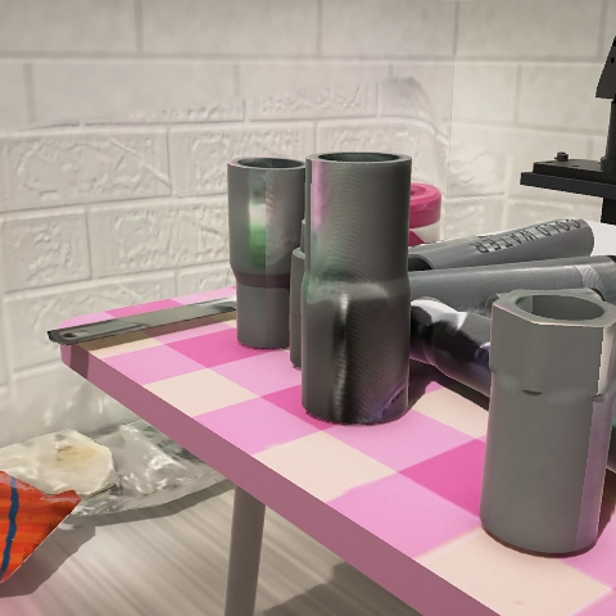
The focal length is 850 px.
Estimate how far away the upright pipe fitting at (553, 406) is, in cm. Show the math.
True size ≈ 6.7 cm
Edge pixels: (544, 551), (561, 291)
Apparent size = √((561 - 544)² + (551 - 291)²) = 261 px
Distance = focal length × true size / apparent size = 850 × 6.7 / 261 = 21.8 cm
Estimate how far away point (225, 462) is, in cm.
28.5
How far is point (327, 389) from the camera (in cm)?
29.1
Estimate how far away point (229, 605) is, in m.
0.431
